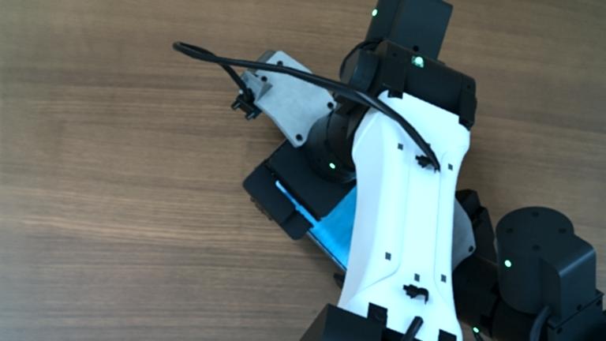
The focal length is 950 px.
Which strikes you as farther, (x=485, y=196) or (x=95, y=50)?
(x=485, y=196)

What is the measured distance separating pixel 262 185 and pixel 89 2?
24.4 cm

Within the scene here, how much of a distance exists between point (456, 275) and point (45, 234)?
34.6 centimetres

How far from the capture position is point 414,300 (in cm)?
48.4

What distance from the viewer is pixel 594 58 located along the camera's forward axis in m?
1.004

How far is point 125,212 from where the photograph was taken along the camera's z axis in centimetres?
82.5

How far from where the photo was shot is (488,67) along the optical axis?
0.964 m

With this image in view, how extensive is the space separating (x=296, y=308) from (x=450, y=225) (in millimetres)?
339

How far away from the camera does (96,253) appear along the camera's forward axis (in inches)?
31.90

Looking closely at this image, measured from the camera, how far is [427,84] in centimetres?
61.1

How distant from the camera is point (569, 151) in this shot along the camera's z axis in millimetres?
968

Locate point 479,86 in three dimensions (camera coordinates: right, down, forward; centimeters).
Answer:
(17.7, -8.5, 95.6)

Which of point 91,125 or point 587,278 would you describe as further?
point 91,125

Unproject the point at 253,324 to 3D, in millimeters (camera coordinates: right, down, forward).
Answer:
(-43, 135, 834)

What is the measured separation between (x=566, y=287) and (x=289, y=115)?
0.831 ft

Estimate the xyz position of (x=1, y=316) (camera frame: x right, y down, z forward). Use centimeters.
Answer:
(-24.6, 11.9, 77.7)

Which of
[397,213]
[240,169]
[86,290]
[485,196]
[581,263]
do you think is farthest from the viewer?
[485,196]

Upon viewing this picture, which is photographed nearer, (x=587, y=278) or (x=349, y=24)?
(x=587, y=278)

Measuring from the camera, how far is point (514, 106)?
96.2 centimetres

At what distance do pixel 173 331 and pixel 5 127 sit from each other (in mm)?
226

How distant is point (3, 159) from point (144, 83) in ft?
0.462

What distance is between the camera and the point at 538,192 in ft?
3.107

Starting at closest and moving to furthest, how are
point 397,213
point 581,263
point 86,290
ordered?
point 397,213 → point 581,263 → point 86,290
